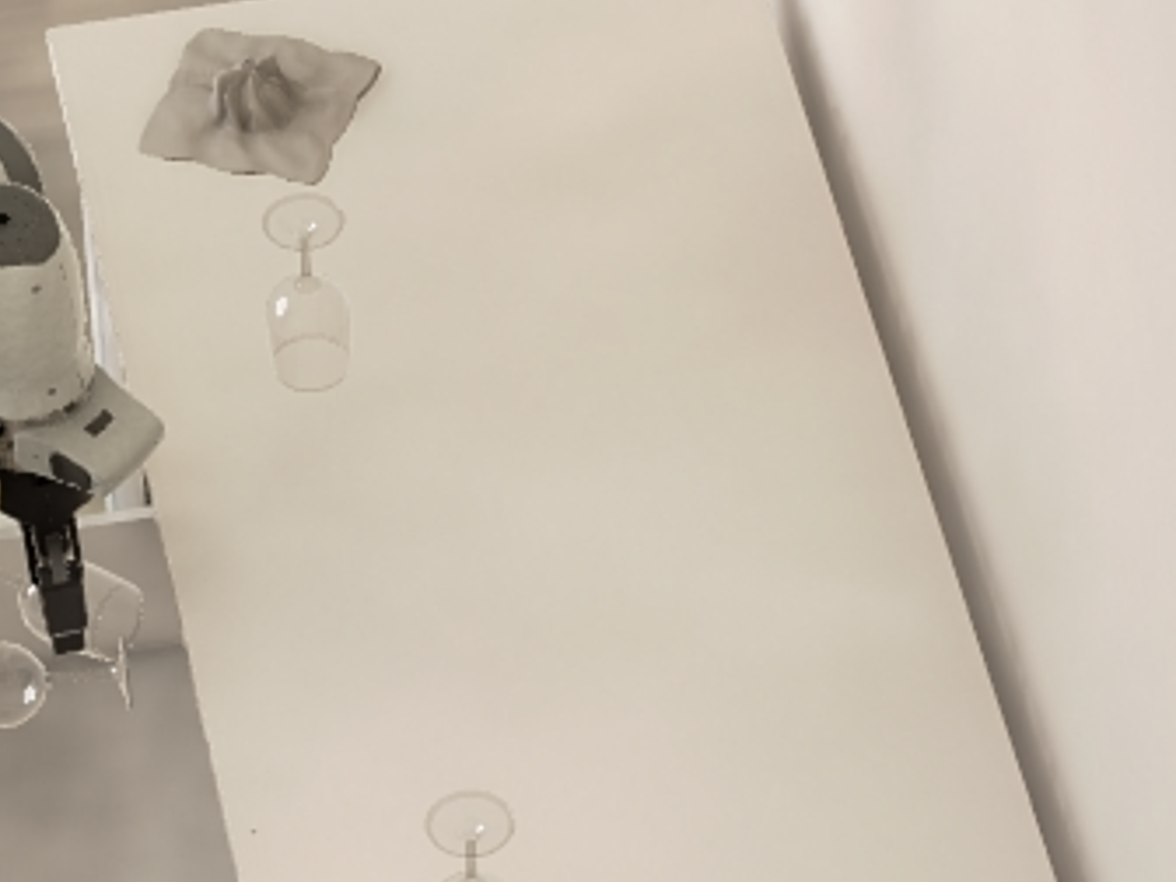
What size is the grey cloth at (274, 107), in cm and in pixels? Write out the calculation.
Real span ~ 13.1 cm
Edge pixels: (168, 86), (349, 123)
Span in pixels = sqrt((349 - 168)**2 + (123 - 86)**2) = 185 px
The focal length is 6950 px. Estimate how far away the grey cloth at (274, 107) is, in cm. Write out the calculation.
Distance = focal length * real span / span in pixels = 6950 * 13.1 / 185 = 492.1 cm
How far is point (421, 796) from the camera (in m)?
4.32
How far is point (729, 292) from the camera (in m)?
4.61
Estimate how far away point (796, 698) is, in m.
4.36
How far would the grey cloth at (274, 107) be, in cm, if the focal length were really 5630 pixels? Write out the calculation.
Distance = focal length * real span / span in pixels = 5630 * 13.1 / 185 = 398.7 cm
